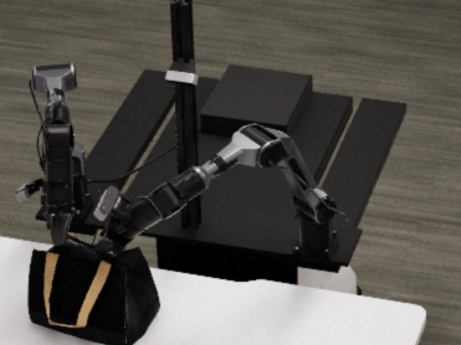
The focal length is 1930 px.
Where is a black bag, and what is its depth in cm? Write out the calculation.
Location: (61, 289)
Opposite edges: (28, 277), (160, 303)
Size in the image = sqrt((160 - 28)^2 + (303 - 277)^2) = 135 px
Real size: about 30.0 cm
Depth = focal length * real size / size in the image = 1930 * 30.0 / 135 = 428.9 cm
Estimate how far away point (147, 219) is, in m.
4.085
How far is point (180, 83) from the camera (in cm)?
431.0
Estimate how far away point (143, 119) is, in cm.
500.3
